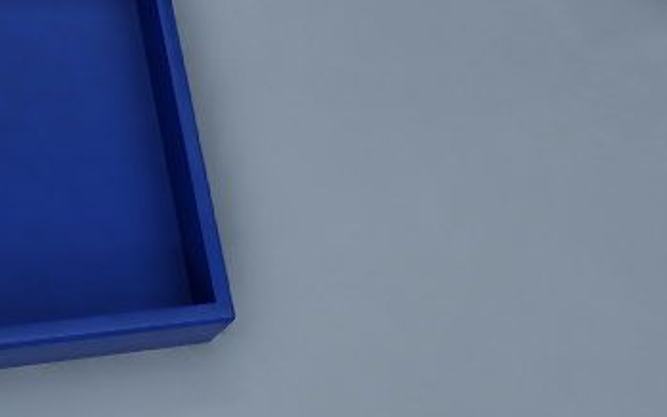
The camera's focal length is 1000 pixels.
- Out of point (610,372) and point (165,117), which one is the farther away?
= point (610,372)
- Out of point (631,308) and point (69,192), which one is the farther away?
= point (631,308)
- Give the depth of point (329,197) relative to the camera. Give it in meters. No need to be exact. Just the number.
= 0.21
- Depth of point (354,249) from the viewer in meters? No need to be exact. Just the number.
= 0.21
- How far is point (505,167) from where the picture was taken in meters? No need to be exact. Just the number.
= 0.23
- I'd like to know the distance between point (329,197) and point (610,372). Give it in meters. No need to be exact. Just the number.
= 0.07
- Estimate, in the real 3D scene, the distance from point (505,167) to point (354,249). Give it in meters. No need to be exact. Just the number.
= 0.04
- How far is it from point (631,308) over to point (69,192) in meters? No need to be exact. Just the number.
= 0.12
